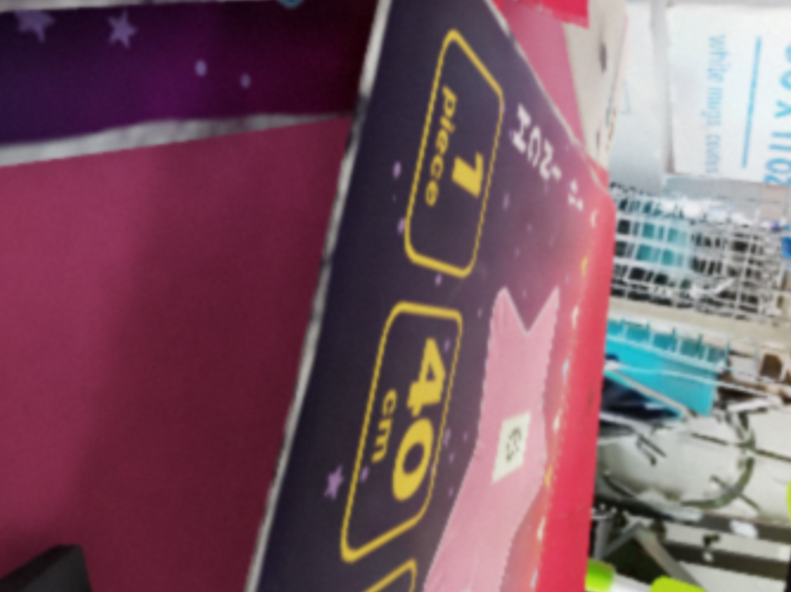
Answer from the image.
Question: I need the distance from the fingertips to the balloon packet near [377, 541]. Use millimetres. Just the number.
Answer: 27

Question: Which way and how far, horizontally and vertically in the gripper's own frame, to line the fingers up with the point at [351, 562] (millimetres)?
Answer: left 13; down 11

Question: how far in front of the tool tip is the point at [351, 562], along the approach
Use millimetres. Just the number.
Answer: 13

